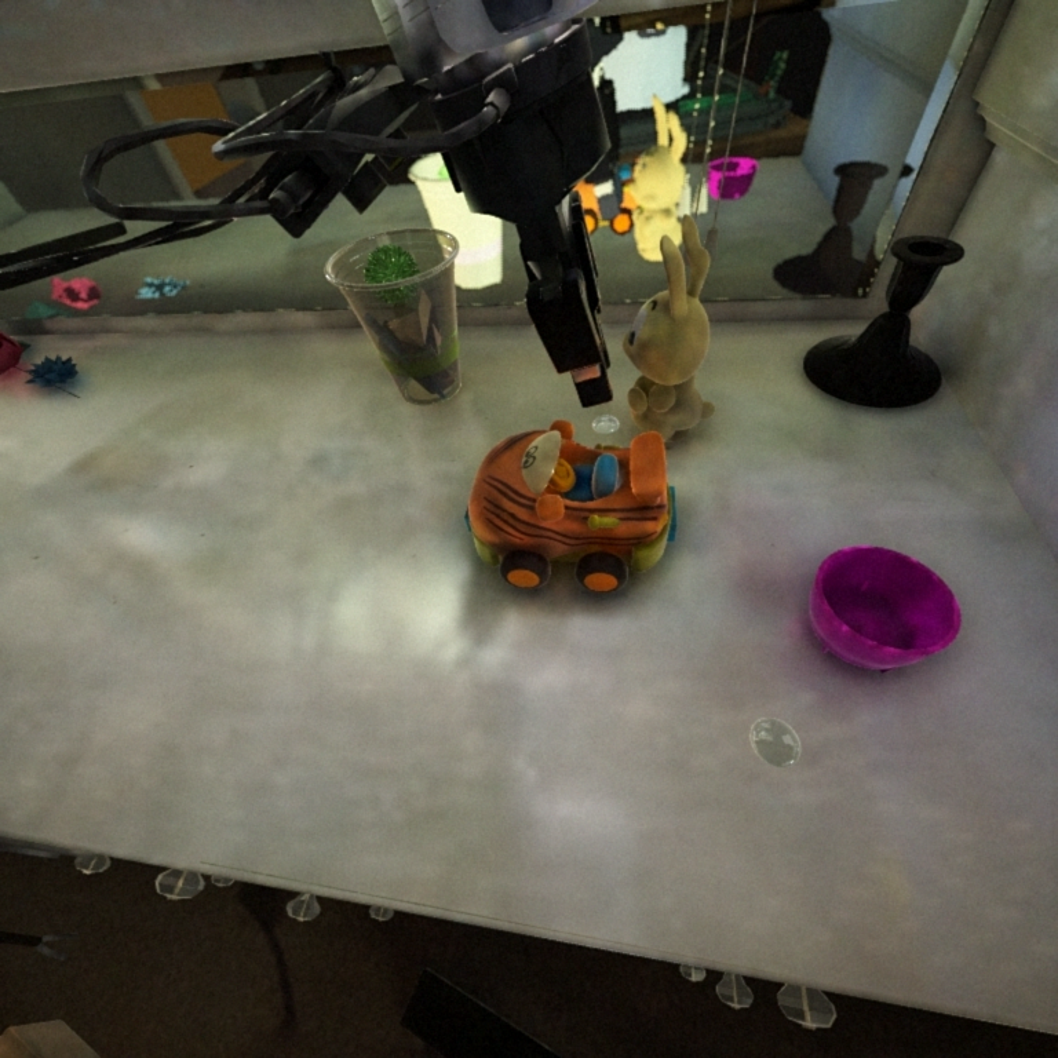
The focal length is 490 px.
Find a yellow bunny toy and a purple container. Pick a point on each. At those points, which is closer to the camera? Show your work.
Yellow bunny toy: at (672, 318), depth: about 28.8 cm
Purple container: at (894, 630), depth: about 25.3 cm
Depths: 25.3 < 28.8
Answer: purple container
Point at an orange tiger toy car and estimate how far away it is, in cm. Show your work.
Location: (532, 522)
Opposite edges: (469, 500), (676, 512)
Apparent size = sqrt((676 - 469)^2 + (512 - 500)^2) = 207 px
Actual size: about 11.8 cm
Depth = focal length * actual size / apparent size = 490 * 11.8 / 207 = 27.9 cm
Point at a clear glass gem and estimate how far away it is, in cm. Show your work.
Location: (785, 752)
Opposite edges: (751, 742), (800, 742)
Apparent size = 800 - 751 = 49 px
Actual size: about 2.1 cm
Depth = focal length * actual size / apparent size = 490 * 2.1 / 49 = 21.0 cm
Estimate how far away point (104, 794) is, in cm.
24.4
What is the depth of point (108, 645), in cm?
29.9
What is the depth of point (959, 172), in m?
0.35
